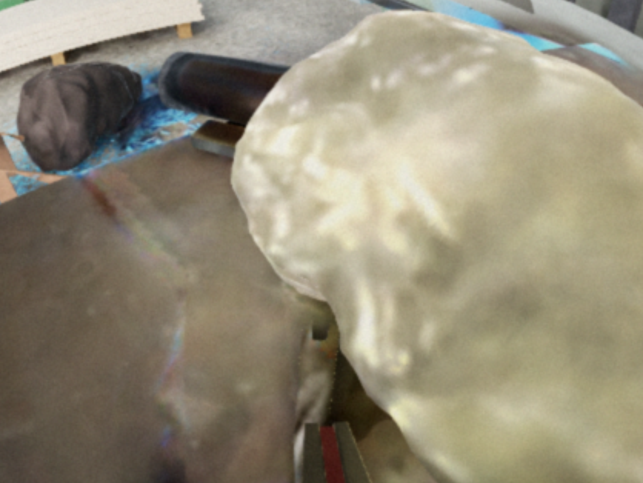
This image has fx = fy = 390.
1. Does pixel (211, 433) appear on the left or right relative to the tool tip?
left
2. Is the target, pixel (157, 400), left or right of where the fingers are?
left
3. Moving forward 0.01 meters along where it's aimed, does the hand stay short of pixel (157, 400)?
yes
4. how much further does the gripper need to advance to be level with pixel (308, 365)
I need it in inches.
1.4 inches
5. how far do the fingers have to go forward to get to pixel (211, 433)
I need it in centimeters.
2.0 centimeters
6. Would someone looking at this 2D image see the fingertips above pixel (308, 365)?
no
